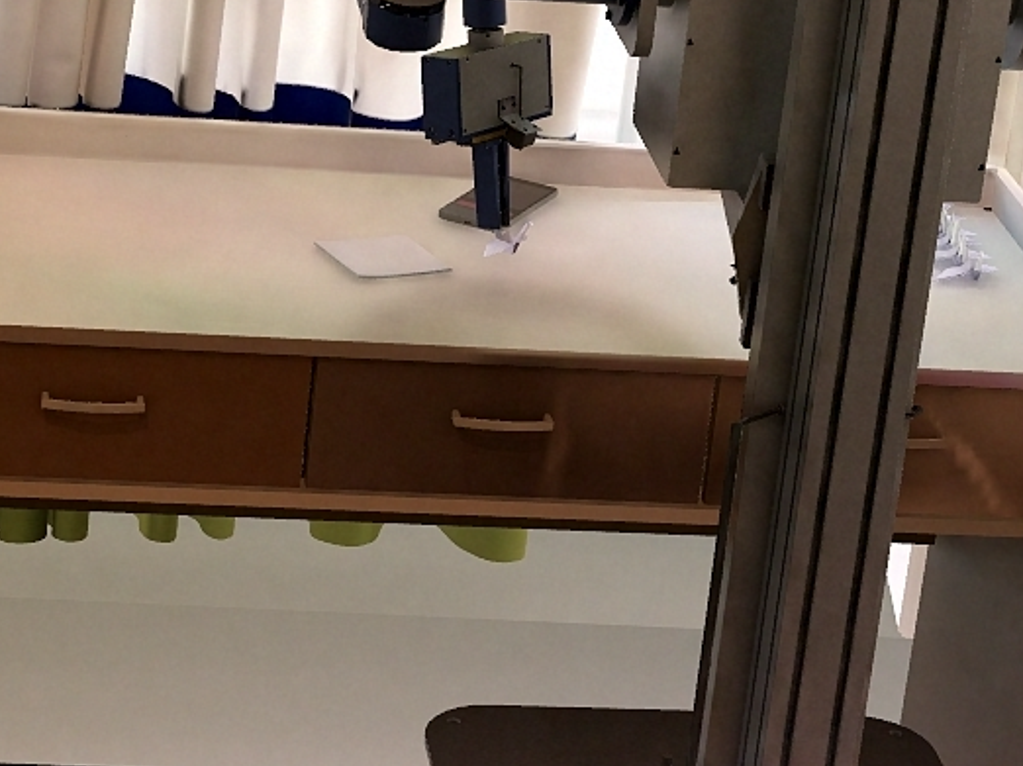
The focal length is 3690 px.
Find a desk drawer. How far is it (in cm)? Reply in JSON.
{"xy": [630, 437], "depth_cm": 355.5}
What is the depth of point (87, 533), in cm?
417.8
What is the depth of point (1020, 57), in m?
3.22
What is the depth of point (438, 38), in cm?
320.3
